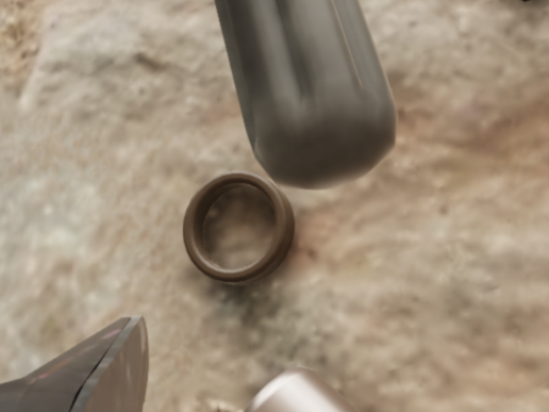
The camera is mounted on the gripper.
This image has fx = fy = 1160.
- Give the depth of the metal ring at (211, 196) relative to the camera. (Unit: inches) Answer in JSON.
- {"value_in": 13.0}
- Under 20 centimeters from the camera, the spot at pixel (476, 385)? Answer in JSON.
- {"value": false}
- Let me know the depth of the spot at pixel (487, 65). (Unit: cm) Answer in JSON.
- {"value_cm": 31.5}
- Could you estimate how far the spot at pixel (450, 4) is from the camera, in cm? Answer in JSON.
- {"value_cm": 32.2}
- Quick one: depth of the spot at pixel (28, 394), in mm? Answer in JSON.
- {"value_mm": 103}
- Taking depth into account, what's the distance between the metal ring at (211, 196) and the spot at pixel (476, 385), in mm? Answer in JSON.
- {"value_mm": 92}
